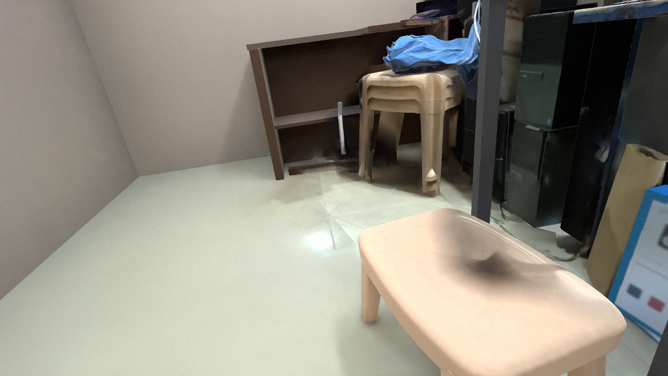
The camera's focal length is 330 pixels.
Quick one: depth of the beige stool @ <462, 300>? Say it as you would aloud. Twenty-three inches.
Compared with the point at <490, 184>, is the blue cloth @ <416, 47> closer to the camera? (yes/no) No.
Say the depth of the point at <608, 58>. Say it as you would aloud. Thirty-six inches.
